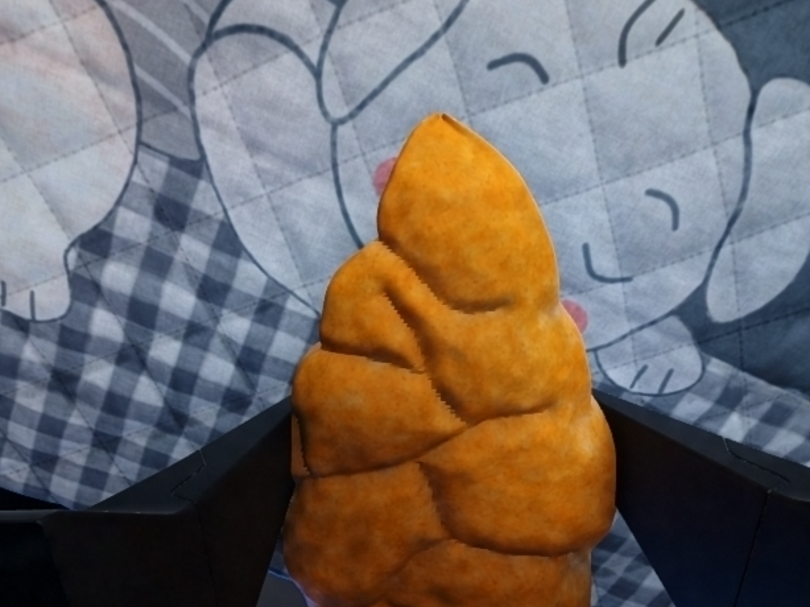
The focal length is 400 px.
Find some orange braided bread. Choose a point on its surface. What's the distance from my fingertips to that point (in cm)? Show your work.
Where the fingertips would meet: at (432, 410), depth ≈ 11.1 cm
Orange braided bread: at (413, 438), depth ≈ 8.3 cm
Forward = object depth − fingertip depth = 8.3 − 11.1 = -2.8 cm
Right of the fingertips ≈ -0.7 cm
Down from the fingertips ≈ -0.1 cm
Straight-line distance = √(forward² + right² + down²) = √((-2.8)² + (-0.7)² + (-0.1)²) = 2.9 cm
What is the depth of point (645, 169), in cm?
12.7
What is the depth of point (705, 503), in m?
0.068
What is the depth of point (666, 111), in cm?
12.1
